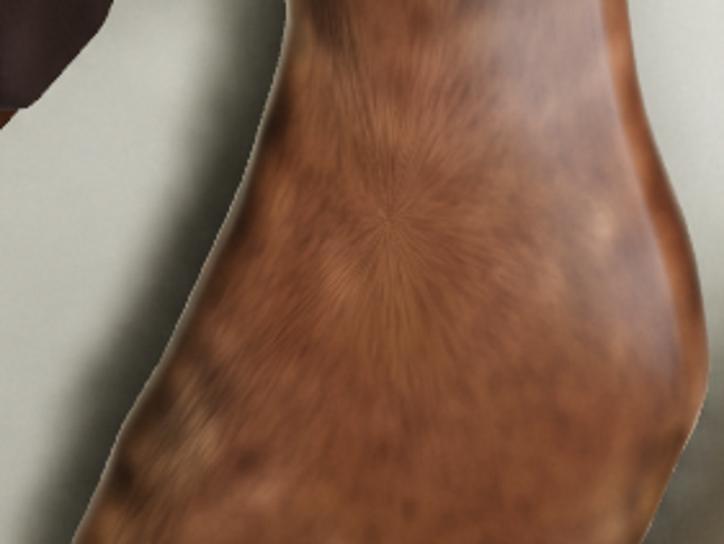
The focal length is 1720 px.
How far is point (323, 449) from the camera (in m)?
0.20
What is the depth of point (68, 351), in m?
0.22
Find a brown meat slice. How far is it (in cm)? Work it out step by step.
Pixel: (380, 372)
Edges: (257, 135), (697, 262)
Apparent size = sqrt((697 - 257)^2 + (262 - 135)^2) = 458 px
Real size ≈ 5.4 cm
Depth = focal length * real size / apparent size = 1720 * 5.4 / 458 = 20.3 cm
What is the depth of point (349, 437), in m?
0.20
